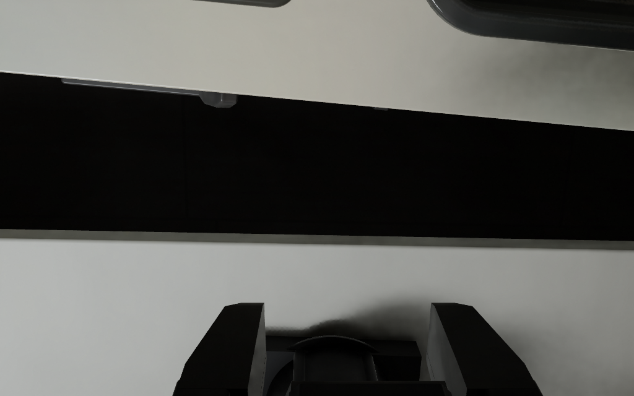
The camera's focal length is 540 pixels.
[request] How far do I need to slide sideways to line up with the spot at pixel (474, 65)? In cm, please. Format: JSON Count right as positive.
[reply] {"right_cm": 7}
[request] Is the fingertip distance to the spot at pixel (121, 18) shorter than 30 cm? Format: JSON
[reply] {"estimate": true}
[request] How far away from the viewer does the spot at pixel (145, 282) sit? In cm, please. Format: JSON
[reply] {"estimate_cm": 41}
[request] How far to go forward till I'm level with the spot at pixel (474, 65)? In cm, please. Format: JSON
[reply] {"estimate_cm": 13}
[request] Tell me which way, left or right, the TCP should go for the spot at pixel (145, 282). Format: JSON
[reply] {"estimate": "left"}
